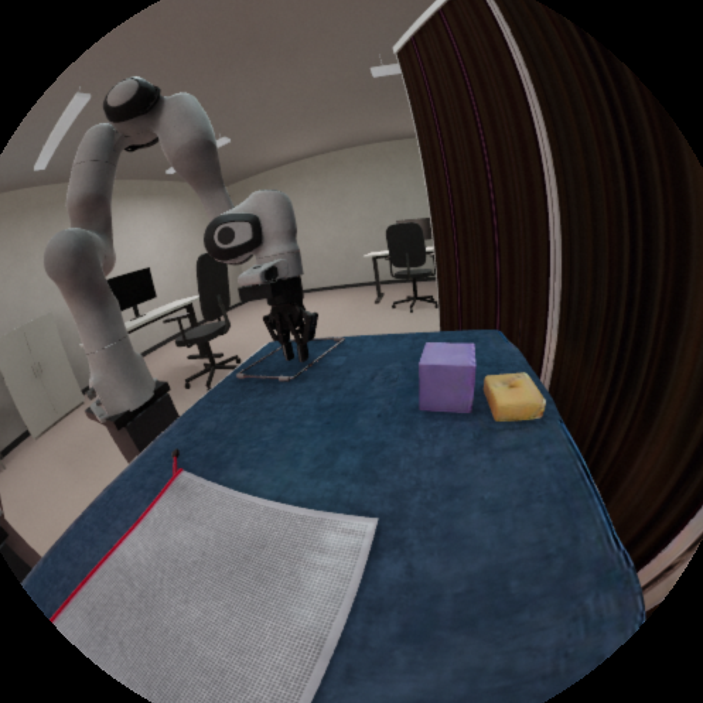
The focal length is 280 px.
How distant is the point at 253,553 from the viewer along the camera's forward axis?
18.4 cm

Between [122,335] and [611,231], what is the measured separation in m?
0.850

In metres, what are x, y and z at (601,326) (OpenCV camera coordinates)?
(0.372, -0.039, 0.290)

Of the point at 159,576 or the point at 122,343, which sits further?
the point at 122,343

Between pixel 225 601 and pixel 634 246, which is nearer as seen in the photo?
pixel 225 601

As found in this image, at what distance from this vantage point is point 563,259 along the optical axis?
418 mm

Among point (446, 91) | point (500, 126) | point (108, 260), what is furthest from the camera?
point (446, 91)

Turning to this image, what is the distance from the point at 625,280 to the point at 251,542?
19.97 inches

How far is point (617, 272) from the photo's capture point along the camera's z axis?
0.232 metres

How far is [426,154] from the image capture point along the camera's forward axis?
2.435 ft

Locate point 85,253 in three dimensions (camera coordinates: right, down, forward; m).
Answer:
(-0.456, -0.170, 0.295)

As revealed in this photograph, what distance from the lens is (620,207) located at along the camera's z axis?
0.192m

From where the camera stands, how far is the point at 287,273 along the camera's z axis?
1.561 feet

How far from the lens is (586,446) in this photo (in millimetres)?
317

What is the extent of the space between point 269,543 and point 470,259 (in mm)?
825

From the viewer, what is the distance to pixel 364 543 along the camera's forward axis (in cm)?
18.6

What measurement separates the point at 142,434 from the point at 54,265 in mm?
377
